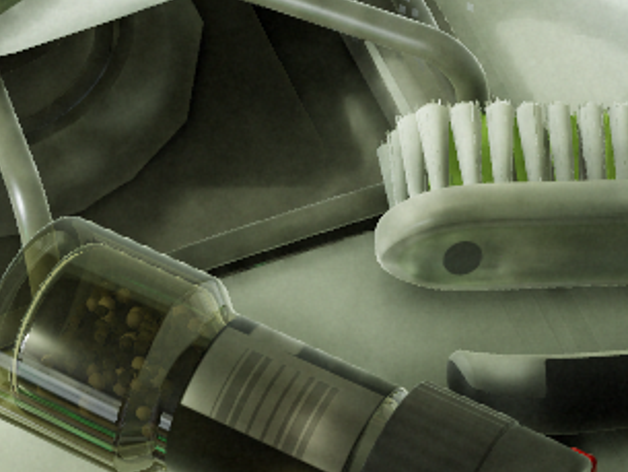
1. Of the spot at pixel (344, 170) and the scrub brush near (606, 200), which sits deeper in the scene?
Probably the spot at pixel (344, 170).
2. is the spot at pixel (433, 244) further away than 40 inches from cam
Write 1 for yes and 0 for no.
0
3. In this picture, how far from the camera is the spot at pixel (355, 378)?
Somewhere near 16 inches.
